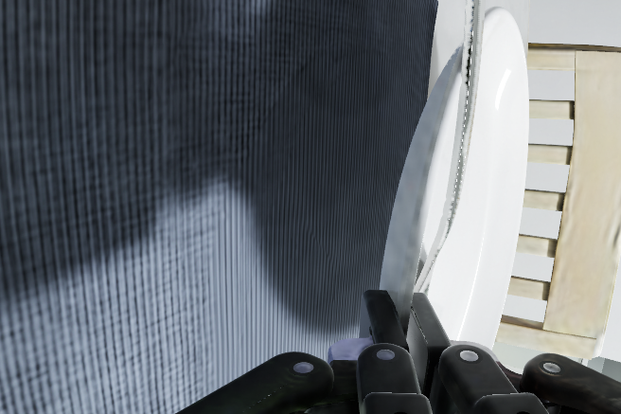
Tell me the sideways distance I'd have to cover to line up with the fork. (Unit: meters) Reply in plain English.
Should be 0.019 meters right.
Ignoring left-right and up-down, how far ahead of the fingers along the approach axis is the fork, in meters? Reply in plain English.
The fork: 0.006 meters.
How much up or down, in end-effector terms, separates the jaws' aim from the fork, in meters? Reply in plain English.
About 0.080 meters up.
